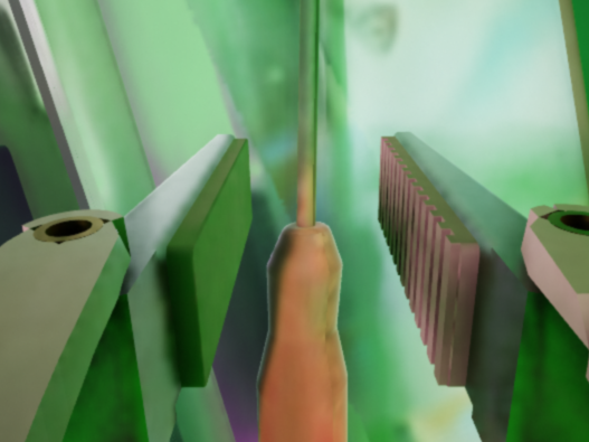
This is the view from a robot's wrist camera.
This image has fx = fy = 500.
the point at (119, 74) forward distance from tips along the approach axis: 5 centimetres
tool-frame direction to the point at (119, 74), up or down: up
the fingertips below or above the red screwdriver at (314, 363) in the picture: above
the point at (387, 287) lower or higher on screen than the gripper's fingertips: lower
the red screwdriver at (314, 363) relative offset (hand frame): right 0 centimetres; down 6 centimetres; forward 1 centimetre
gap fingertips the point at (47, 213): 7 centimetres
